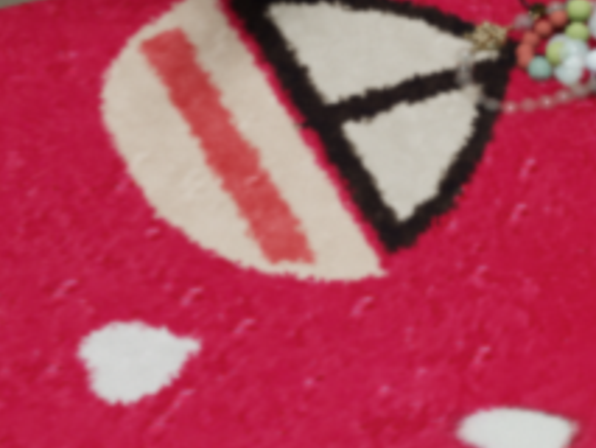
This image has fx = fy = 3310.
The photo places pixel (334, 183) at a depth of 99 cm.
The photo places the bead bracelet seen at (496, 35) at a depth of 104 cm.
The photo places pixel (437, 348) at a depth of 94 cm.
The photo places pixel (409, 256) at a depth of 97 cm.
